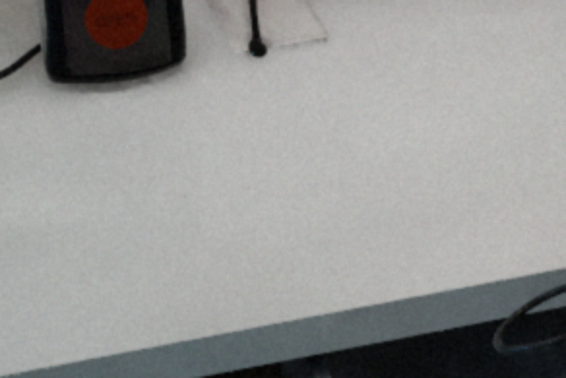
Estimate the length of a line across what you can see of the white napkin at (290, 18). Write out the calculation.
True size ≈ 5.1 cm
Edges: (258, 24), (315, 15)
Size in the image = sqrt((315 - 258)^2 + (24 - 15)^2) = 58 px
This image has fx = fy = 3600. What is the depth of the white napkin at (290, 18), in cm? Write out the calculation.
Depth = focal length * true size / size in the image = 3600 * 5.1 / 58 = 316.6 cm
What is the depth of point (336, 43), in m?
3.083
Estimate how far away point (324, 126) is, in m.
2.990
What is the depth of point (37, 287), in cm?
284.1
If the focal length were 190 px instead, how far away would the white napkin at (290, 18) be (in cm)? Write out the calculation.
Depth = focal length * true size / size in the image = 190 * 5.1 / 58 = 16.7 cm
